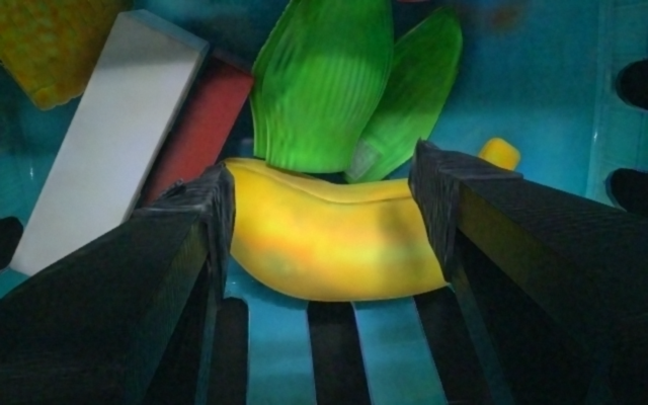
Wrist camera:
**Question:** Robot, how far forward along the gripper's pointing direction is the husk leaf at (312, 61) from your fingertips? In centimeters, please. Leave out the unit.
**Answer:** 2.9

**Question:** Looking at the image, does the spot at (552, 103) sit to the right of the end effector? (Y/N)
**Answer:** Y

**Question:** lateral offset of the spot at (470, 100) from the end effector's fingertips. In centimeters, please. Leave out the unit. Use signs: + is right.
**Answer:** +4.9

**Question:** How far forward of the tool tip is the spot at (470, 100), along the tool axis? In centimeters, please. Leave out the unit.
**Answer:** 5.1

